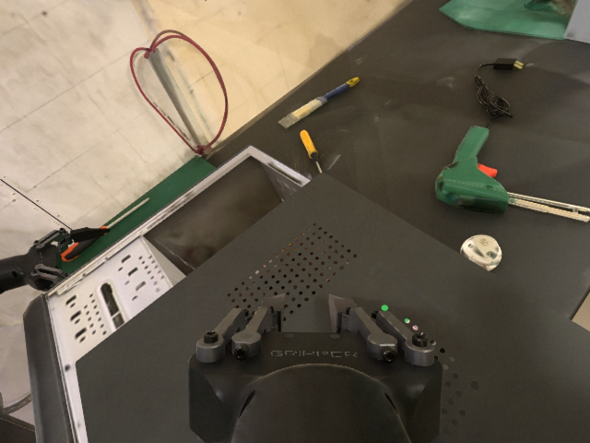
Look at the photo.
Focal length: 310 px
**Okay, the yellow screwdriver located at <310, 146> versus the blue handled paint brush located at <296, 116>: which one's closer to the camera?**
the yellow screwdriver

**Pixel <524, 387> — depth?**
199 mm

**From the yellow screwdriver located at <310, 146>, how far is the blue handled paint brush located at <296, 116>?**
144 mm

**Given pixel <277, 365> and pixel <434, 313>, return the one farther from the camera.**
pixel <434, 313>

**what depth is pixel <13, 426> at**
403 mm

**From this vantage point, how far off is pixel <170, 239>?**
460 mm

